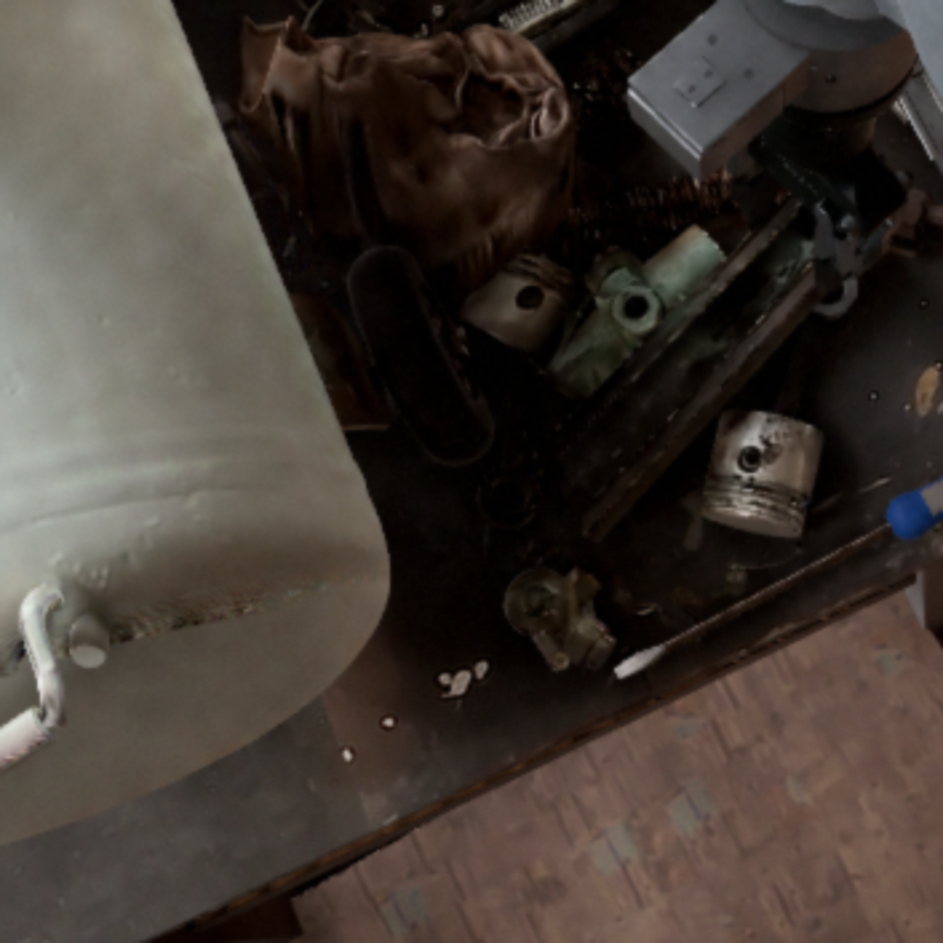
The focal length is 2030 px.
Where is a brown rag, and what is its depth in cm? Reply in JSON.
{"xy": [458, 116], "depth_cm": 95.9}
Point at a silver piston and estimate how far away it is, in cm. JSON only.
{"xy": [786, 452], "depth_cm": 95.8}
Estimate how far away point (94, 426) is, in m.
0.685
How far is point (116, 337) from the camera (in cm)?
70.4
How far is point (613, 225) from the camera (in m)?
1.010
